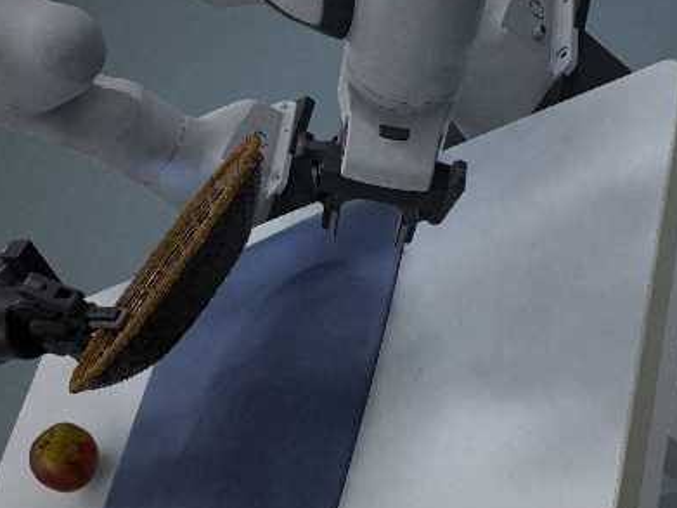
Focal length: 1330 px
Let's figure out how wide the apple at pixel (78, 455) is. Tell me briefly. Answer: Close to 0.08 m.
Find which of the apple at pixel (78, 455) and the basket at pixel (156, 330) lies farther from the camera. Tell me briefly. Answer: Probably the apple.
